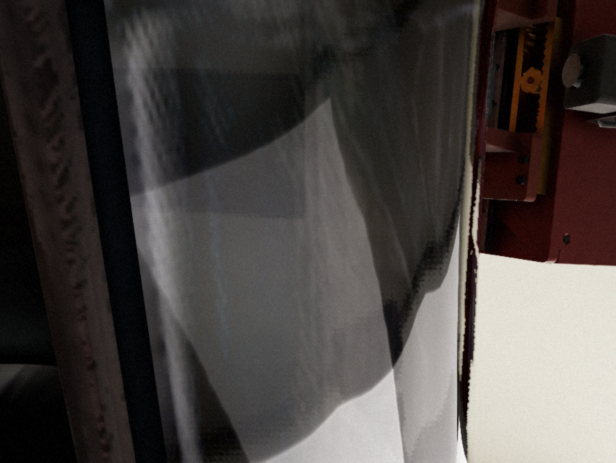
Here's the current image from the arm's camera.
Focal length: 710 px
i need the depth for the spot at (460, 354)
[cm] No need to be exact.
11 centimetres
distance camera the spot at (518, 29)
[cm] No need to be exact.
29 centimetres
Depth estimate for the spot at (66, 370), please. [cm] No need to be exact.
7 centimetres
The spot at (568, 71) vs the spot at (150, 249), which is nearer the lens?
The spot at (150, 249)
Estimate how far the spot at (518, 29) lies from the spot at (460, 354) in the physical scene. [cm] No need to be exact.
22 centimetres
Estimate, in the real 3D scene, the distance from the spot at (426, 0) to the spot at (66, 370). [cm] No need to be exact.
6 centimetres
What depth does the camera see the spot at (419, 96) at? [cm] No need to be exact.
8 centimetres
